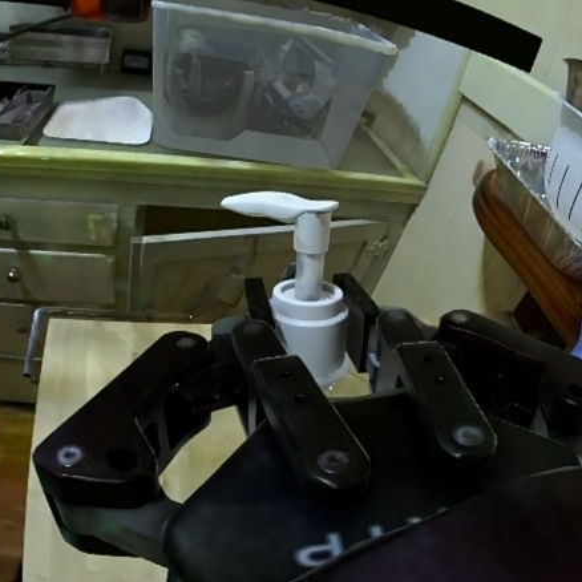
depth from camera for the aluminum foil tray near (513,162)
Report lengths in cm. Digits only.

58.1

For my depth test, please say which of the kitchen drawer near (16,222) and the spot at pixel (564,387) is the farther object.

kitchen drawer near (16,222)

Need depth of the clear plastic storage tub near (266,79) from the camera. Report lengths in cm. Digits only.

72.6

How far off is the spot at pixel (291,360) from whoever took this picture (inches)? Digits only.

4.0

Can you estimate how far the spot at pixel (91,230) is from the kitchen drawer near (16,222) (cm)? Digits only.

15.6

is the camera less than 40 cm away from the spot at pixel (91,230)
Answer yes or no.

No

